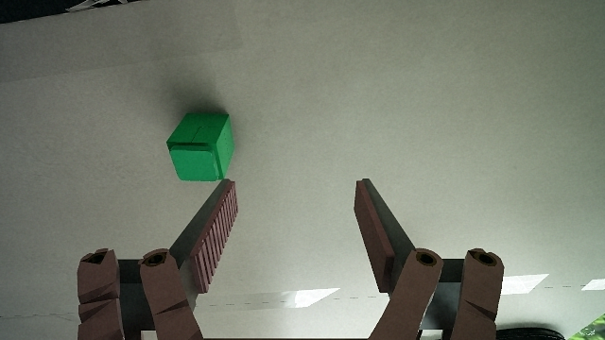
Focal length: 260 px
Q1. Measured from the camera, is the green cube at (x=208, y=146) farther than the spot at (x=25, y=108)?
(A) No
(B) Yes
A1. A

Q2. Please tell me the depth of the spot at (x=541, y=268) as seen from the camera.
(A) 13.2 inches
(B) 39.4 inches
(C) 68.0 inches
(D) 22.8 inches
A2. A

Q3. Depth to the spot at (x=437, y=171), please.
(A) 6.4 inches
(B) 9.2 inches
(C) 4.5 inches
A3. B

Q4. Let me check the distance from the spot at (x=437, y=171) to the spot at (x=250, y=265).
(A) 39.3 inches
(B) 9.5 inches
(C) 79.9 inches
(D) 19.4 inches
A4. B

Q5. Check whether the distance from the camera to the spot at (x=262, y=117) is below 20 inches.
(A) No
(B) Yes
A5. B

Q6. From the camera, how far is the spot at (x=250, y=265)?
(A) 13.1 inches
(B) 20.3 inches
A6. A

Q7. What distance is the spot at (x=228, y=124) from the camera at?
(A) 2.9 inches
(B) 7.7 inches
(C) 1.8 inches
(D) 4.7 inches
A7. B

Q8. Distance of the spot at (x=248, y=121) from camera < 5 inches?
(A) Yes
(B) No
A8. B

